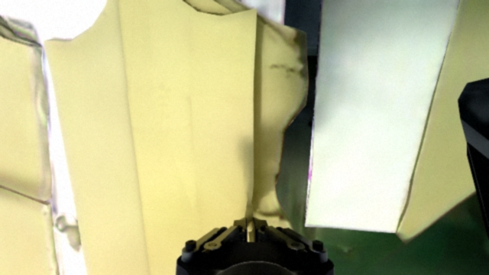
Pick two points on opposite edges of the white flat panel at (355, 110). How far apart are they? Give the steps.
Actual size ≈ 17.6 cm
Opposite edges: (314, 106), (426, 117)
Apparent size = √((426 − 314)² + (117 − 106)²) = 113 px
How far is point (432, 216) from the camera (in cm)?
34.5
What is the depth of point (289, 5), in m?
0.611
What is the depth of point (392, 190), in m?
0.330
